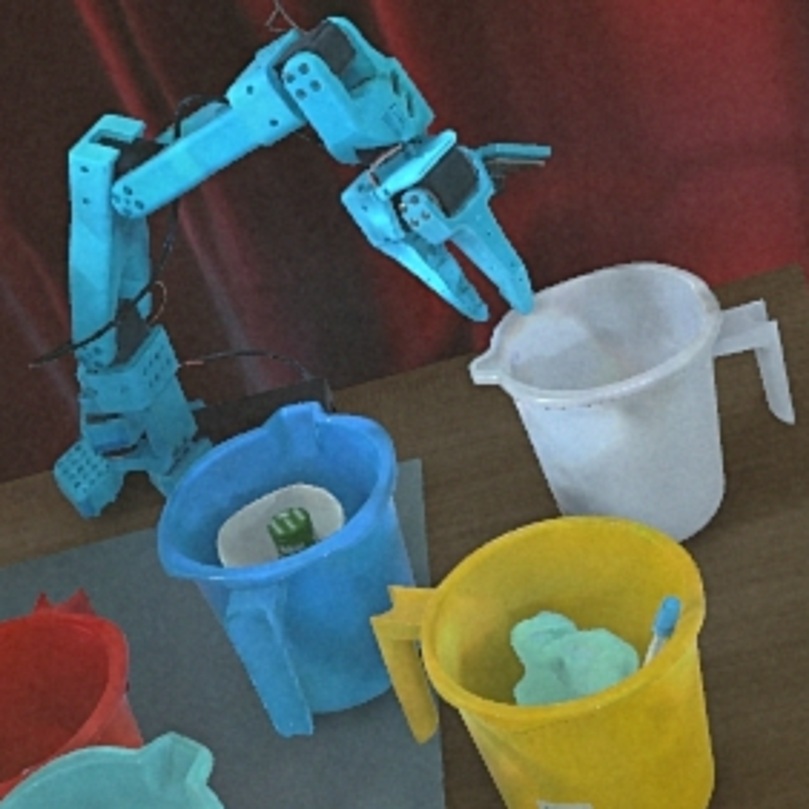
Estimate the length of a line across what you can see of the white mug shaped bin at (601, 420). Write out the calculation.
Actual size ≈ 14.1 cm
Edges: (539, 464), (765, 314)
Apparent size = sqrt((765 - 539)^2 + (464 - 314)^2) = 271 px
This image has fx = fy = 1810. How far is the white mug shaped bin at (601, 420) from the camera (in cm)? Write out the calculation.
Distance = focal length * actual size / apparent size = 1810 * 14.1 / 271 = 94.2 cm
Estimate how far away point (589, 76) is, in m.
1.349
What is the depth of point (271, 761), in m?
0.934
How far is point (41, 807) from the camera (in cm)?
79.3
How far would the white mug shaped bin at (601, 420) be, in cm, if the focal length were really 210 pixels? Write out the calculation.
Distance = focal length * actual size / apparent size = 210 * 14.1 / 271 = 10.9 cm
